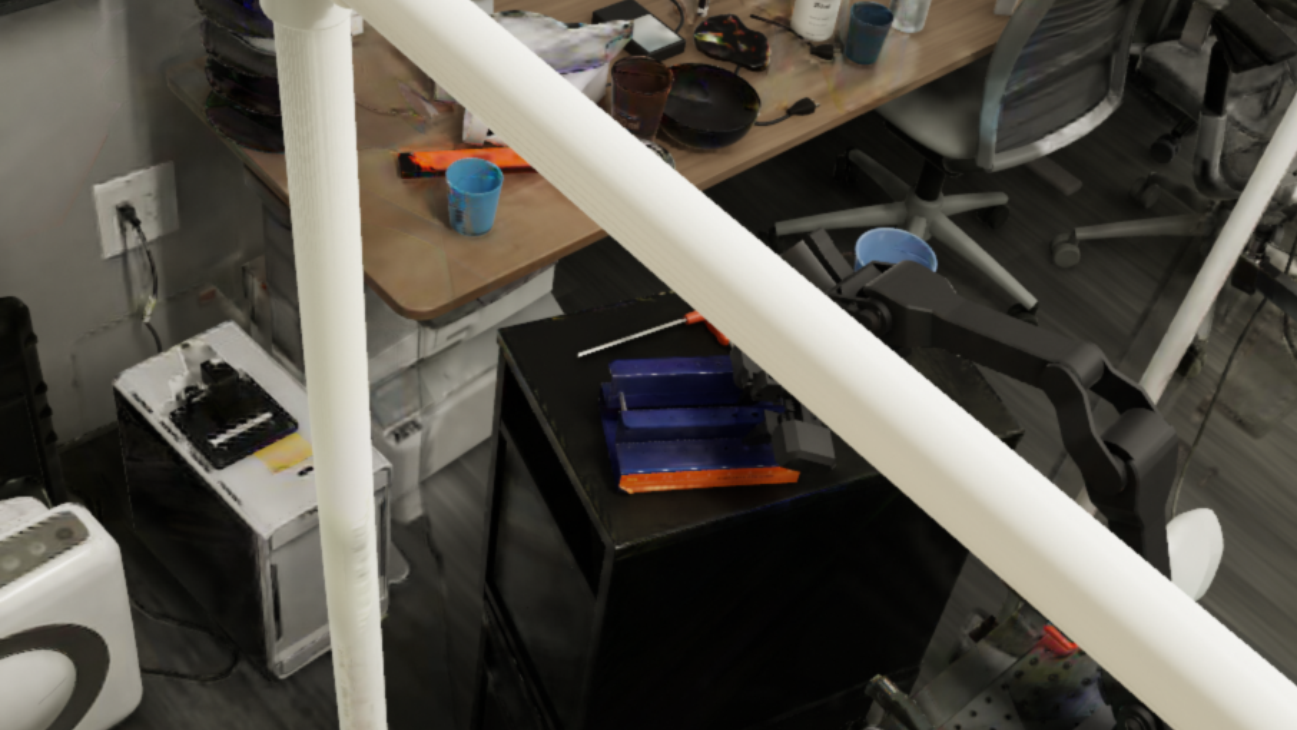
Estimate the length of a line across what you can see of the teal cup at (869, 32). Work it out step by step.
Physical size ≈ 10.2 cm
Edge pixels: (865, 64), (873, 1)
Size in pixels = √((873 − 865)² + (64 − 1)²) = 64 px
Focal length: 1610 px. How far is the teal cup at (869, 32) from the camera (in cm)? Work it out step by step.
Depth = focal length × physical size ÷ size in pixels = 1610 × 10.2 ÷ 64 = 256.6 cm
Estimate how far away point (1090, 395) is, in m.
3.268
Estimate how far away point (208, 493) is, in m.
2.283
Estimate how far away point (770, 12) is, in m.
2.716
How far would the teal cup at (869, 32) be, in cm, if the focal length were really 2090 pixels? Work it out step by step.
Depth = focal length × physical size ÷ size in pixels = 2090 × 10.2 ÷ 64 = 333.1 cm
